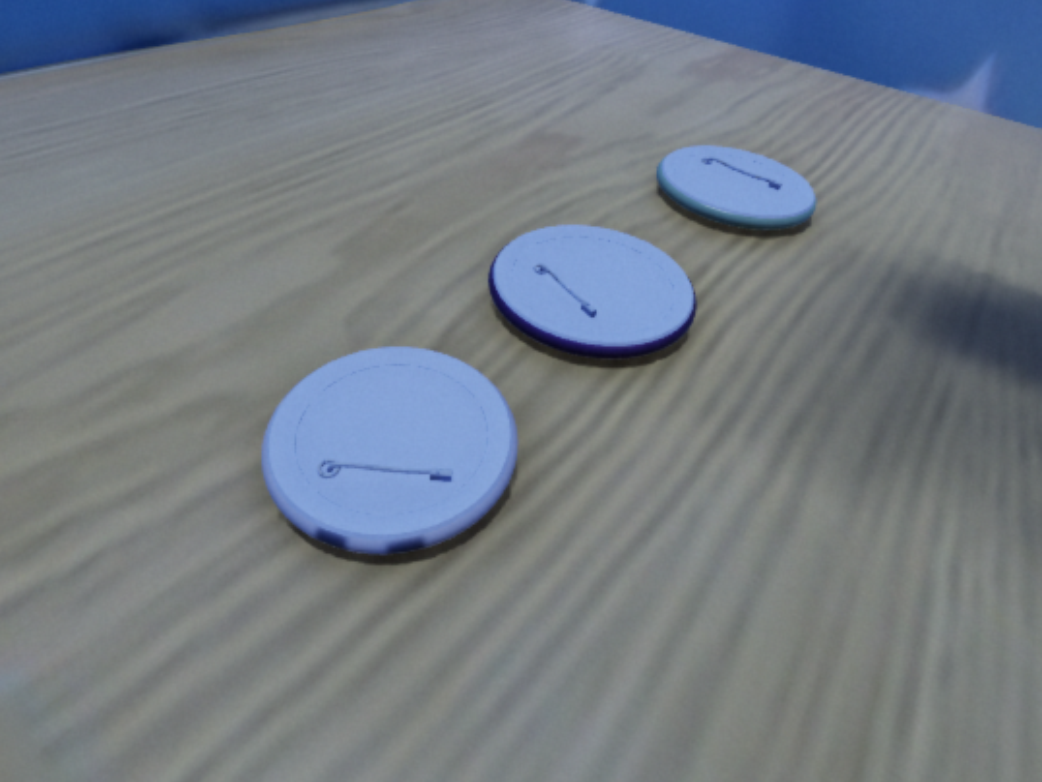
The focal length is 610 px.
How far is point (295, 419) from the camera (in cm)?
10.7
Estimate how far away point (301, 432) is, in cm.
10.5
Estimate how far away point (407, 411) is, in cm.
11.1
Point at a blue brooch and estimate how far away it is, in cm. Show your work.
Location: (742, 179)
Edge pixels: (658, 165), (814, 210)
Size in pixels = sqrt((814 - 658)**2 + (210 - 165)**2) = 162 px
True size ~ 4.8 cm
Depth = focal length * true size / size in pixels = 610 * 4.8 / 162 = 18.1 cm
